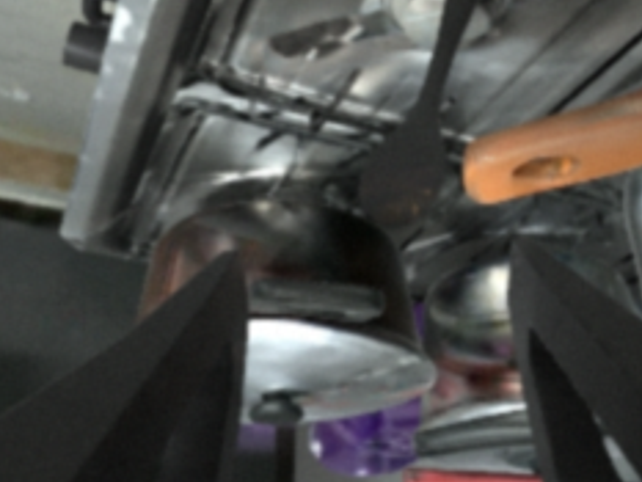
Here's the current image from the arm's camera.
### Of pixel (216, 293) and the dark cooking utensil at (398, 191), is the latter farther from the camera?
Yep.

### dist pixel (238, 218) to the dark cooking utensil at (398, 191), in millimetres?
Roughly 109 mm.

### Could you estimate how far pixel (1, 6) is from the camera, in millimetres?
Roughly 1553 mm.

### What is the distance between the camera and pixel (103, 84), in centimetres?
Roughly 43.2 cm.

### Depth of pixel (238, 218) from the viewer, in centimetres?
Roughly 46.9 cm.

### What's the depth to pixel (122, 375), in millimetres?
Roughly 75 mm.

